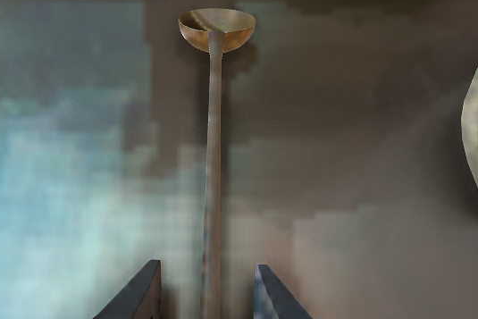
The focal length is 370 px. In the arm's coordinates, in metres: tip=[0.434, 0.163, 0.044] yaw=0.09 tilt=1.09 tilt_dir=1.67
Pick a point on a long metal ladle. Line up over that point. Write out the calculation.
Long metal ladle: at (223, 33)
Going straight down, the gripper lands at: (207, 285)
Error right in the picture ≈ 0.003 m
Error up in the picture ≈ 0.099 m
Picture right, in the arm's axes = (cos(yaw), sin(yaw)) = (cos(0.09), sin(0.09)) = (0.996, 0.090)
Picture up, in the arm's axes = (-sin(yaw), cos(yaw)) = (-0.090, 0.996)
Move = error right · picture right + error up · picture up = 0.003 · (0.996, 0.090) + 0.099 · (-0.090, 0.996) = (-0.006, 0.099) m
Target = tip + move = (0.434, 0.163) + (-0.006, 0.099) = (0.428, 0.262) m
Distance to move = √((-0.006)² + 0.099²) = 0.099 m
Lined up to begin with (within 0.02 m)? 0.099 ≥ 0.02, so no
